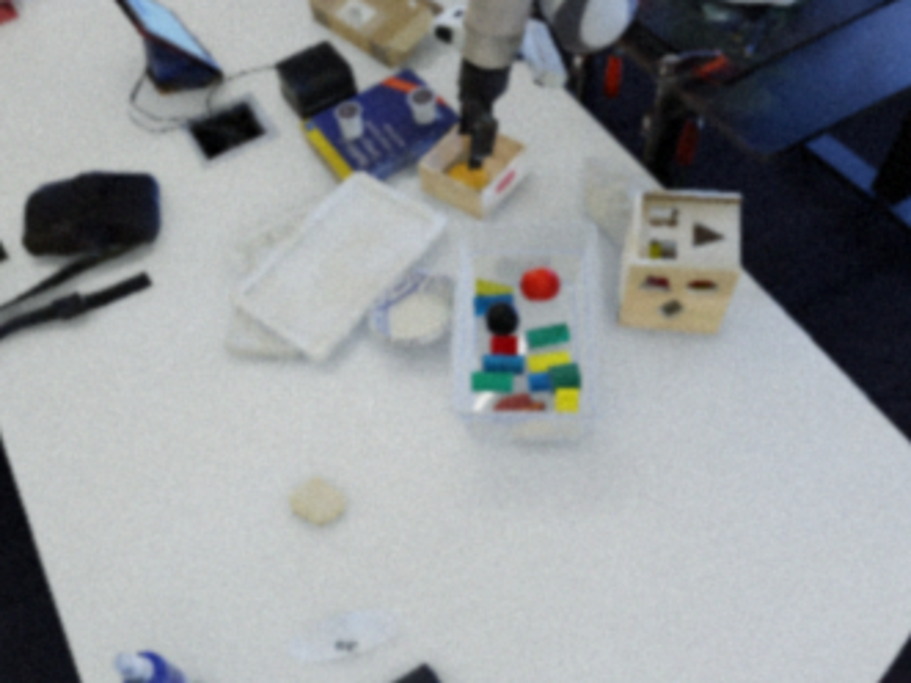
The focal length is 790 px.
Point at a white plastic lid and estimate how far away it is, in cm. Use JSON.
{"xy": [372, 216], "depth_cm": 131.8}
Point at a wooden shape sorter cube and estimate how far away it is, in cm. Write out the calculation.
Position in the image: (683, 265)
Edge pixels: (676, 330), (687, 190)
Apparent span = sqrt((687 - 676)^2 + (330 - 190)^2) = 140 px
True span ≈ 19.7 cm
Distance from the camera = focal length * true span / apparent span = 790 * 19.7 / 140 = 111.2 cm
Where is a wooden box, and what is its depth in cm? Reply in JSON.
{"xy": [441, 163], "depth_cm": 138.2}
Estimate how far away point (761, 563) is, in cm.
97.2
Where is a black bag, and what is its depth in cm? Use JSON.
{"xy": [119, 207], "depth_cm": 140.7}
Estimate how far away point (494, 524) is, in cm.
105.0
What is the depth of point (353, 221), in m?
1.317
